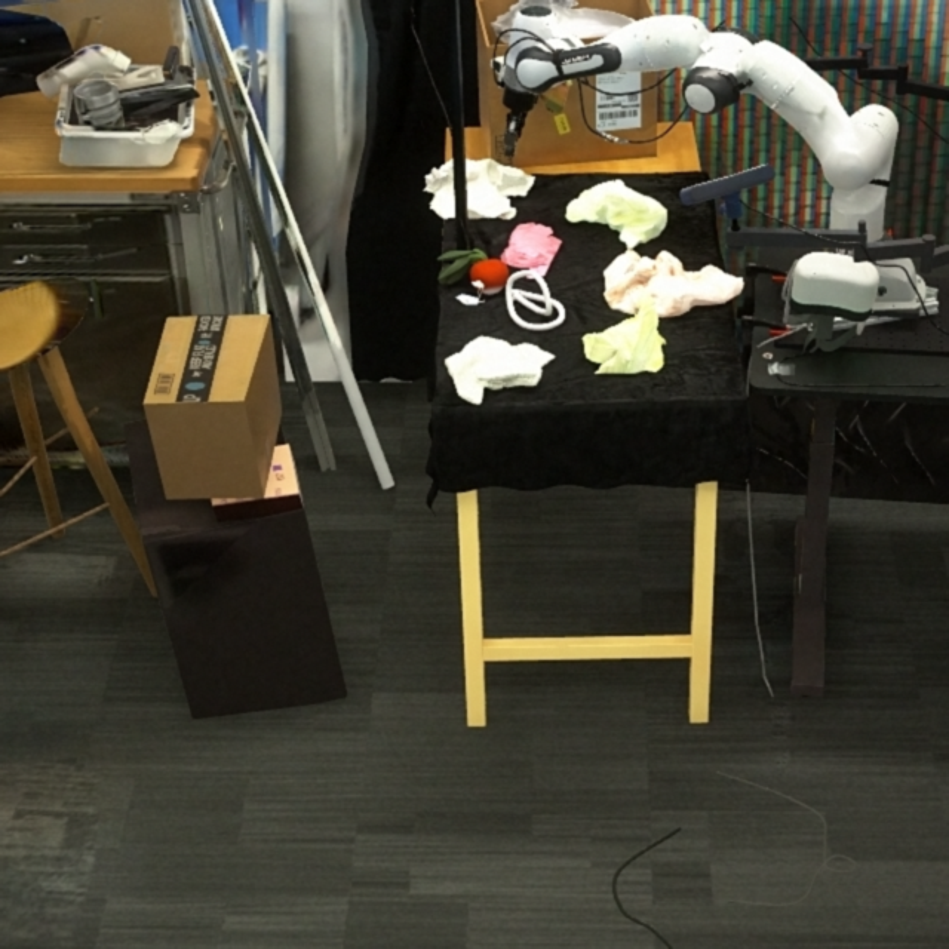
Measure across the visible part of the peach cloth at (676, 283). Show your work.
Physical size ≈ 28.8 cm
Edge pixels: (604, 283), (744, 283)
Apparent size = 744 - 604 = 140 px
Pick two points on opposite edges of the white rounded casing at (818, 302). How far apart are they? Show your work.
Physical size ≈ 17.0 cm
Edge pixels: (787, 298), (871, 310)
Apparent size = √((871 - 787)² + (310 - 298)²) = 85 px
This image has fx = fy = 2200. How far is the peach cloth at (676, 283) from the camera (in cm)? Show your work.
Depth = focal length × physical size / apparent size = 2200 × 28.8 / 140 = 452.6 cm
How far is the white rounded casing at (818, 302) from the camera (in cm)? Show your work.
Depth = focal length × physical size / apparent size = 2200 × 17.0 / 85 = 440.0 cm
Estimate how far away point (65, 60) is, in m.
5.10
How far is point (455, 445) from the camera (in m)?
4.33
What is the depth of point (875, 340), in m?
4.56
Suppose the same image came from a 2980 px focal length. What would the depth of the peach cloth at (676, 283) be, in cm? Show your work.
Depth = focal length × physical size / apparent size = 2980 × 28.8 / 140 = 613.0 cm
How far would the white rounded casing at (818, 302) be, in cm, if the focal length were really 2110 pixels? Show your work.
Depth = focal length × physical size / apparent size = 2110 × 17.0 / 85 = 422.0 cm
